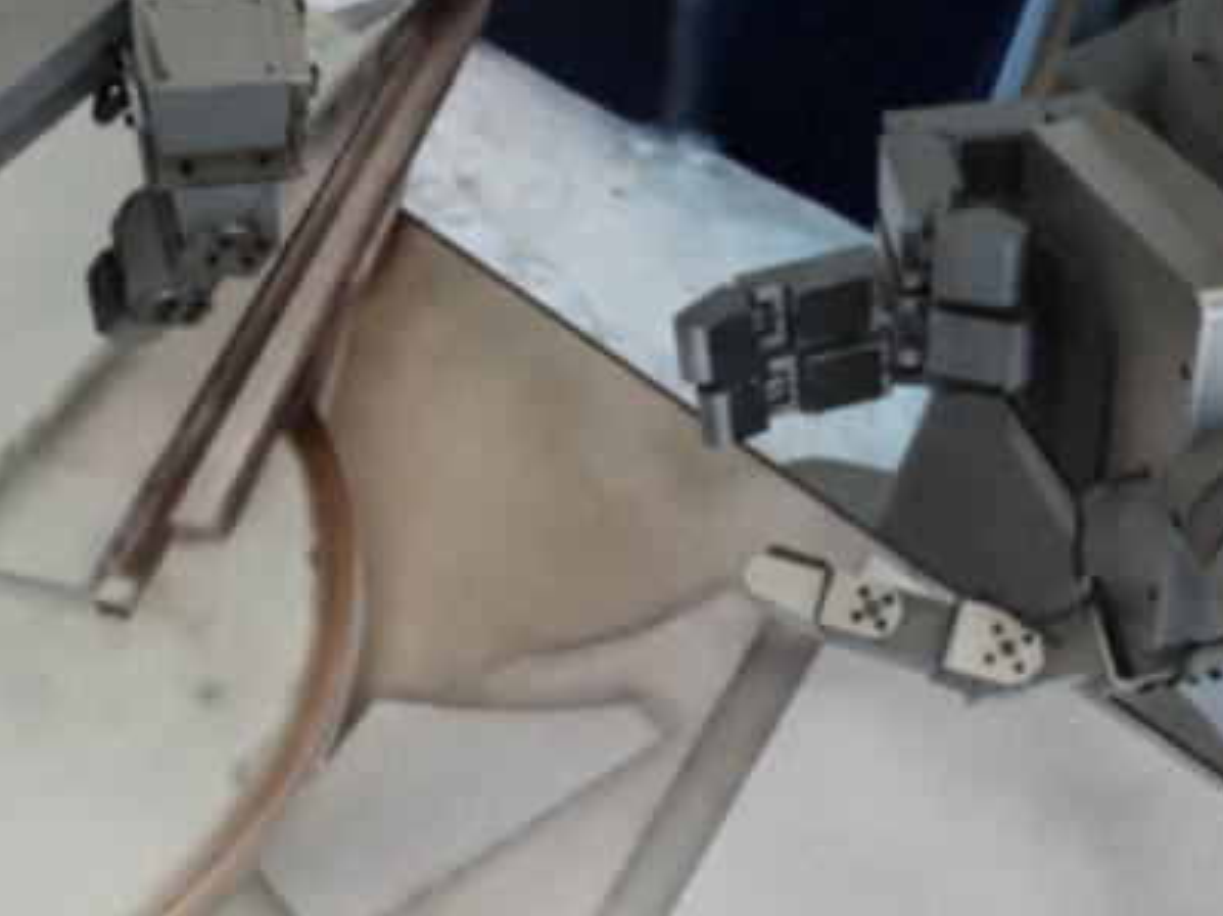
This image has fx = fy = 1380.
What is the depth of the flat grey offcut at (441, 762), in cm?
54.2
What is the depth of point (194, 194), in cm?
35.8
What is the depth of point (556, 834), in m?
0.517
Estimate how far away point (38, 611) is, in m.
0.482
